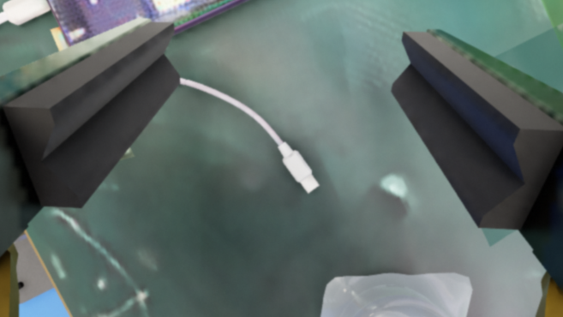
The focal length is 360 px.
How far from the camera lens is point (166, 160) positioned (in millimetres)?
180

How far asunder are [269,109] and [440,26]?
98 millimetres

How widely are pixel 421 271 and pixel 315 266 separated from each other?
0.056 meters

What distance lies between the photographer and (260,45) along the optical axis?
0.588ft

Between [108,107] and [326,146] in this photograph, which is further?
[326,146]

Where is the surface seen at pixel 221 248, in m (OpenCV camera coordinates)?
(-0.031, 0.046, 0.184)

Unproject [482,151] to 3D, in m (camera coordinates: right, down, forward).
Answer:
(0.040, -0.001, 0.071)

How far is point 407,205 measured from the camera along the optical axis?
18.8cm

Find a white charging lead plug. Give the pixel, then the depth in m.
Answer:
(296, 168), 0.177 m

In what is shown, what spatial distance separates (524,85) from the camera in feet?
0.226

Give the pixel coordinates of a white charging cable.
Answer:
(238, 103)

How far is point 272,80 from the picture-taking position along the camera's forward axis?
18.0 cm

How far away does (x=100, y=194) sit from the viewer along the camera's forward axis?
0.179 meters

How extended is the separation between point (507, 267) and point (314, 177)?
0.374ft

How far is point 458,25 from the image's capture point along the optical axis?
0.604ft

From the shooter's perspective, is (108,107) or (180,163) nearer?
(108,107)

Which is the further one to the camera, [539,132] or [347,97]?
[347,97]

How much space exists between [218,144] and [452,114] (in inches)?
4.73

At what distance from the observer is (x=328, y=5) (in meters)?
0.180
